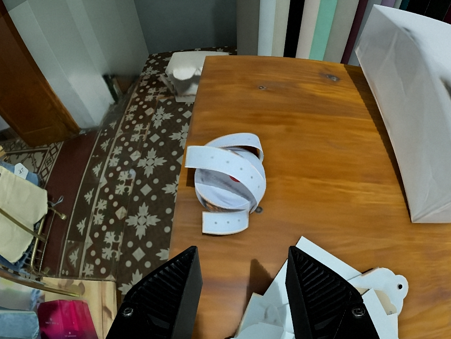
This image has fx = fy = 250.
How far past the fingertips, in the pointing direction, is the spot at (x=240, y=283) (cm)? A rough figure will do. Approximately 6 cm.
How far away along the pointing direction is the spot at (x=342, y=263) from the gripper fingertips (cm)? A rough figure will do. Approximately 6 cm.
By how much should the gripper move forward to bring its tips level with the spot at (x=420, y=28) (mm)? Approximately 153 mm.
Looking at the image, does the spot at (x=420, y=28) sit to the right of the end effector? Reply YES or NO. YES.
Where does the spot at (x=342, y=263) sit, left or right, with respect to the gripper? Right.
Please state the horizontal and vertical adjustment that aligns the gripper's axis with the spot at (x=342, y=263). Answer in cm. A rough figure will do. Right: 9 cm / down: 6 cm.
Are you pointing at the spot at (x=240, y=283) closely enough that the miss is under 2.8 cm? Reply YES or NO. NO.
